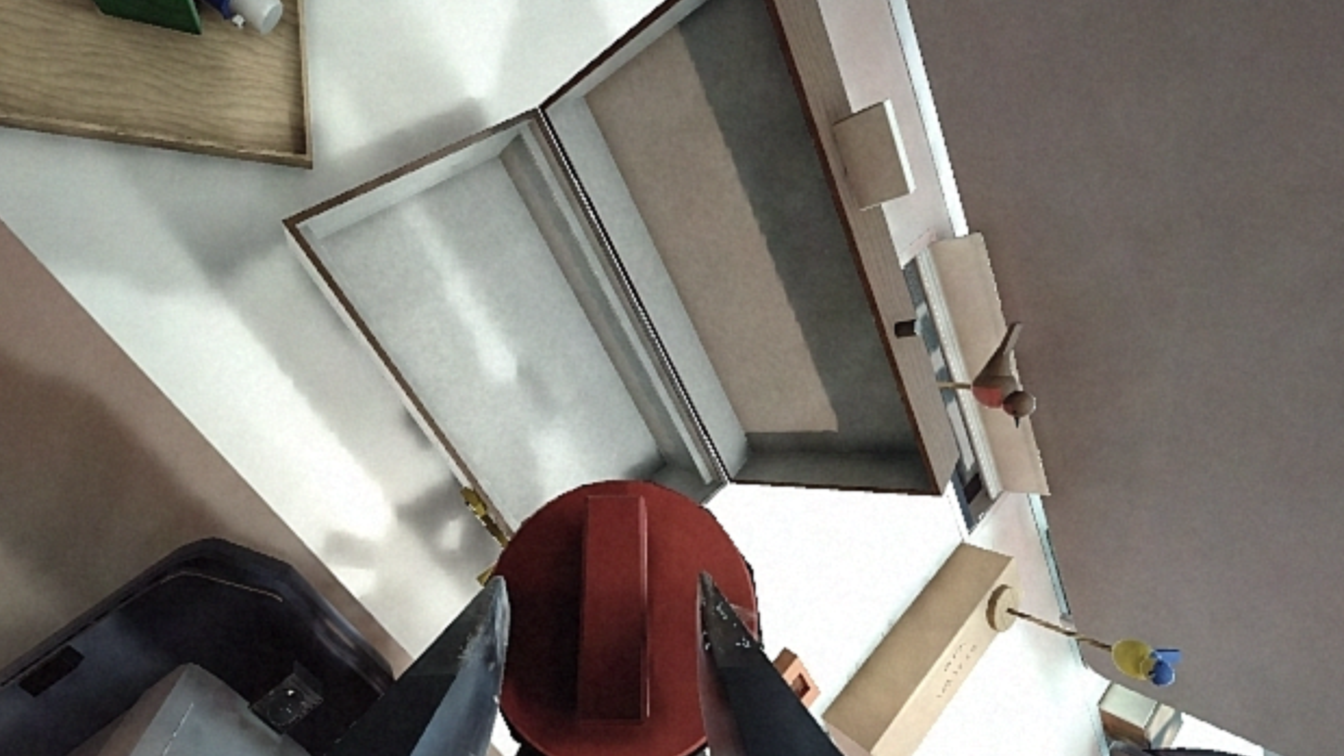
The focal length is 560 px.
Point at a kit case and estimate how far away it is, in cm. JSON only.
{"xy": [774, 263], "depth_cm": 32.3}
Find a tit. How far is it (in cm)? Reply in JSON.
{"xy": [1002, 620], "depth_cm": 64.5}
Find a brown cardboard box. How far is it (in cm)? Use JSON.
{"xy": [956, 596], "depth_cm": 65.8}
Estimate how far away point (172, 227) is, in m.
0.303
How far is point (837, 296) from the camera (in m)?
0.311
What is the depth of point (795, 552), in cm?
57.1
